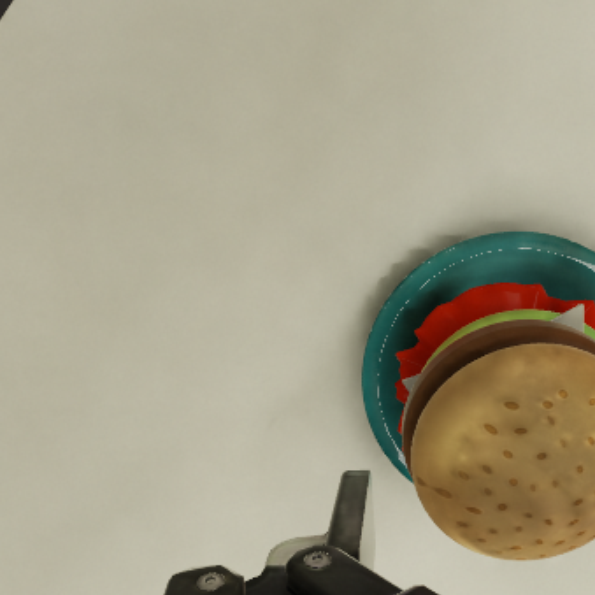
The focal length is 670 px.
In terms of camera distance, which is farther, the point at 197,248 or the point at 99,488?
the point at 99,488

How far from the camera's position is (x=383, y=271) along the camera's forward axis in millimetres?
216

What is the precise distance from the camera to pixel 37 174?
22.7 cm

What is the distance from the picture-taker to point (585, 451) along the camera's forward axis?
0.145 metres

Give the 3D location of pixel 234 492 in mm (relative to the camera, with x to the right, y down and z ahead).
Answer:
(-25, 72, 242)

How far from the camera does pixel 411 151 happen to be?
0.206 meters

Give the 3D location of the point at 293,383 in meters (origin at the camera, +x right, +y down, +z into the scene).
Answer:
(-0.001, 0.029, 0.229)

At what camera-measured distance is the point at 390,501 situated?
0.767ft

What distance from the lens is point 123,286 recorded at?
0.758 feet

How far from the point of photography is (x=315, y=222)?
0.216 metres

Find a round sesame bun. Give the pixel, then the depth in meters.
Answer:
(483, 481), 0.151 meters

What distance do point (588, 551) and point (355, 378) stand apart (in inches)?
4.54

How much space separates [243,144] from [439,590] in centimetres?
18.1

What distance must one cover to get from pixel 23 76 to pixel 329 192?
0.118 meters

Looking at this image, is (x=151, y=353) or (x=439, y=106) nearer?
(x=439, y=106)

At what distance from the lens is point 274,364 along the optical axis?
22.9 centimetres

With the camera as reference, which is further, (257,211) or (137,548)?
(137,548)

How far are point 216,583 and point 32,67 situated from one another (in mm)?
191
